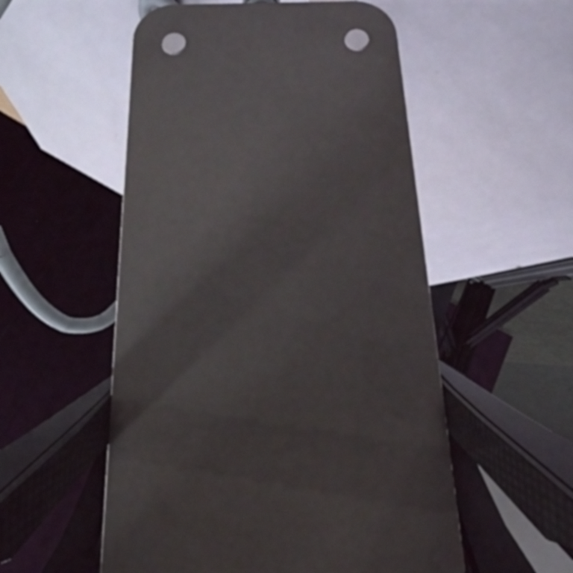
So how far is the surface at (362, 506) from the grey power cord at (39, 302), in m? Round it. 0.16m
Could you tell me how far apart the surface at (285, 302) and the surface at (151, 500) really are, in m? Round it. 0.05m
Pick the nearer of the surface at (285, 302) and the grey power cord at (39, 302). the surface at (285, 302)
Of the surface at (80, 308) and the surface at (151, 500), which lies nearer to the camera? the surface at (151, 500)
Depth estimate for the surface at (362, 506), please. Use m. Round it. 0.07m
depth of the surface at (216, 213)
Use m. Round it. 0.09m
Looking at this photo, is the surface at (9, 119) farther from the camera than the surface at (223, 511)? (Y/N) Y
